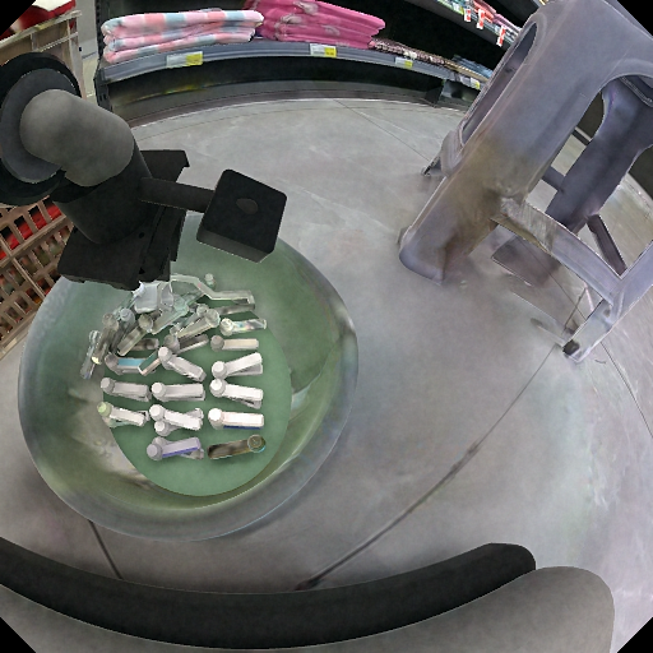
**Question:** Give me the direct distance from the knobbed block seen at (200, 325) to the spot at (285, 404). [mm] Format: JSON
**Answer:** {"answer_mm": 111}

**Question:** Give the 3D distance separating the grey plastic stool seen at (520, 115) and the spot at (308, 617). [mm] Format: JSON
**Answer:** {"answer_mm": 450}

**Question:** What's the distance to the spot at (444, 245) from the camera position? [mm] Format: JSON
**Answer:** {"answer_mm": 356}

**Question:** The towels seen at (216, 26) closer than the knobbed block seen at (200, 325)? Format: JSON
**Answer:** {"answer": false}

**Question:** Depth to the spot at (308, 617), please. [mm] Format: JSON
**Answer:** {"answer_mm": 115}

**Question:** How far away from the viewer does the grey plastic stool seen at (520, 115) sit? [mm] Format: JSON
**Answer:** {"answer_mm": 210}

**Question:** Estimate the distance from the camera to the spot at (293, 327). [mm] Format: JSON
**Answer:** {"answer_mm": 293}

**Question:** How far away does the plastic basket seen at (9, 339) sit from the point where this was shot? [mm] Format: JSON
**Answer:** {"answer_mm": 228}

